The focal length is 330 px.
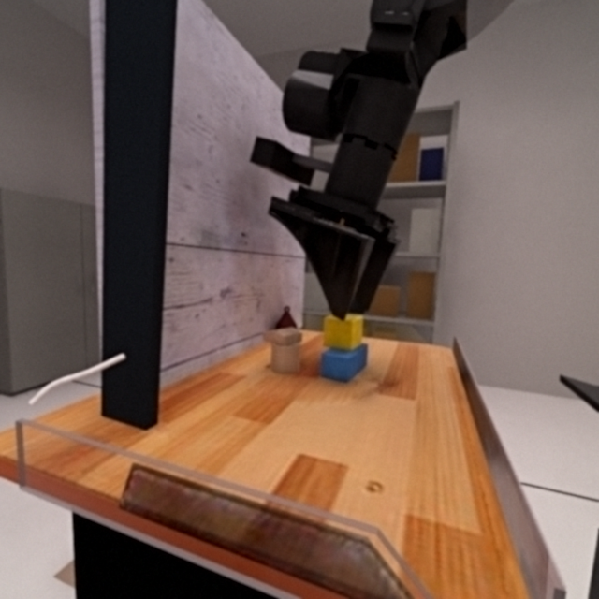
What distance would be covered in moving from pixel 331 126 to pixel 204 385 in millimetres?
276

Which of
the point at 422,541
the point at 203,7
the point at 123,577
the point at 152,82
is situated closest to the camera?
the point at 422,541

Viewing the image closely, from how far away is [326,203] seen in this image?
30.1 centimetres

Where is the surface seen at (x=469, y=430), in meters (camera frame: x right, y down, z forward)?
(0.120, 0.093, 0.231)

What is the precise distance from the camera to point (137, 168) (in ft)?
0.684

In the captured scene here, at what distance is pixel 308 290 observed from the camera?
7.649 feet

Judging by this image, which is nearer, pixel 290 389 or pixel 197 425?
pixel 197 425

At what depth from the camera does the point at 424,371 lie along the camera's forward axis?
36.0 centimetres

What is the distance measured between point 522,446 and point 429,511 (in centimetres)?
190.6

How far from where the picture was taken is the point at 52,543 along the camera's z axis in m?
0.979

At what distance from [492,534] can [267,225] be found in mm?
375

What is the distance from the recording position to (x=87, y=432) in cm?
20.9

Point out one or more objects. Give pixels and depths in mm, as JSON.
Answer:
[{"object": "beige block", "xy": [287, 334], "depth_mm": 332}, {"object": "blue rectangular block", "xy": [354, 361], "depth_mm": 321}, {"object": "beige wooden cylinder", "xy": [281, 363], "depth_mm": 331}, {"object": "yellow cube block", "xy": [335, 330], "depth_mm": 334}]

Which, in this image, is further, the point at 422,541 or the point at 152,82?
the point at 152,82

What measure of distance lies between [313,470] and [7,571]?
4.087 feet

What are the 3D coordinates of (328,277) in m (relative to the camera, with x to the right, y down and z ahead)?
(0.027, -0.020, 0.299)

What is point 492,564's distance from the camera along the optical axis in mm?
127

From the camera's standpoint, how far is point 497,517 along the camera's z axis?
0.498ft
